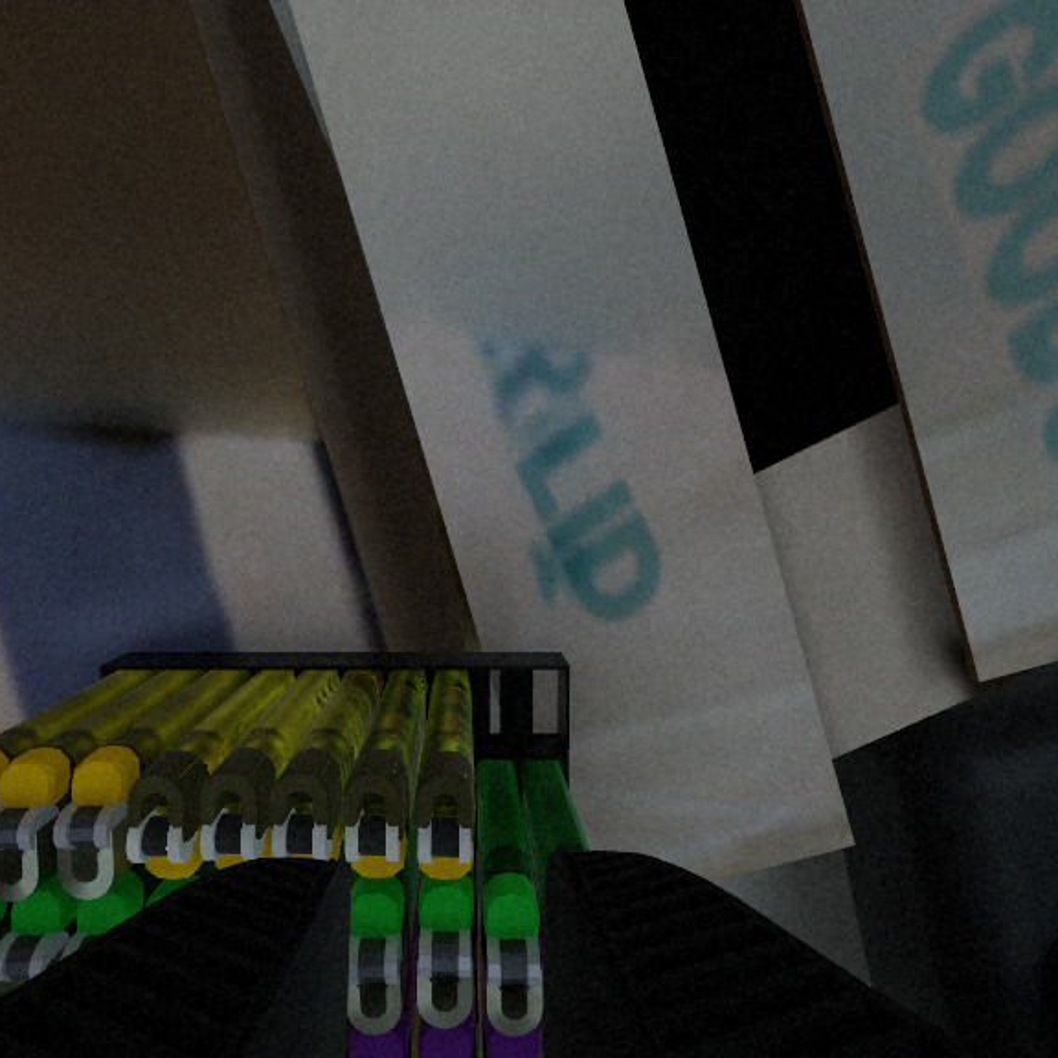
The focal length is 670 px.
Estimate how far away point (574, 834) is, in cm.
13.8
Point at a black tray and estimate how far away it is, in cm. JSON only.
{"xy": [507, 742], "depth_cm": 18.5}
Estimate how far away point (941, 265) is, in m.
0.192
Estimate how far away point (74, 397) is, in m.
0.189
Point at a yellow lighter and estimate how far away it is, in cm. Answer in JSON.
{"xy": [364, 832], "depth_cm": 11.3}
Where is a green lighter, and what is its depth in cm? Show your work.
Location: (515, 910)
Opposite edges: (479, 899), (536, 895)
Apparent span = √((536 − 479)² + (899 − 895)²) = 57 px
Real span ≈ 1.0 cm
Depth = focal length × real span ÷ apparent span = 670 × 1.0 ÷ 57 = 11.8 cm
